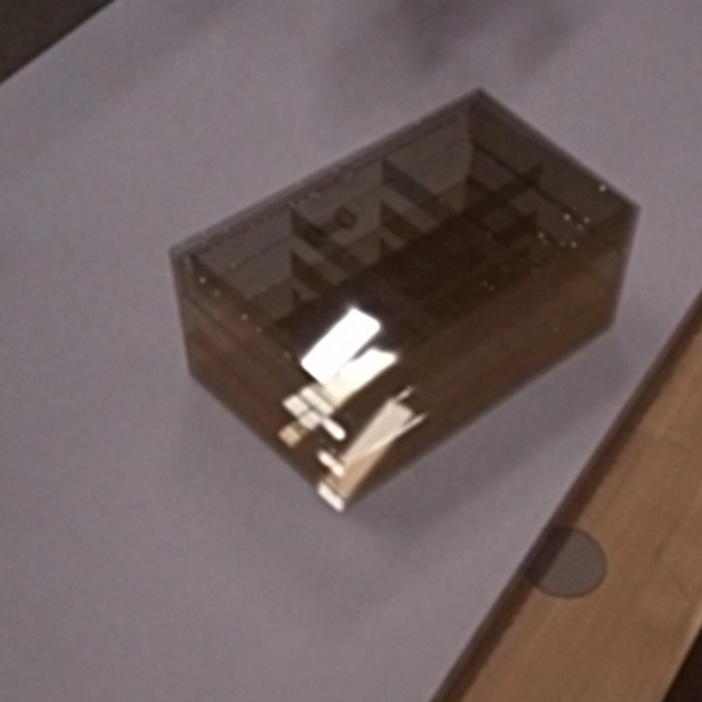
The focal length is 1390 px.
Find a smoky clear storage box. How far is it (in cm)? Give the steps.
Position in the image: (472, 312)
Edges: (221, 404), (578, 159)
Size in the image = sqrt((578 - 221)^2 + (404 - 159)^2) = 433 px
True size ≈ 25.6 cm
Distance = focal length * true size / size in the image = 1390 * 25.6 / 433 = 82.2 cm
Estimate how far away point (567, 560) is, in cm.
81.2
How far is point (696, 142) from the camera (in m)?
1.023
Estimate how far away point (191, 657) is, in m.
0.718
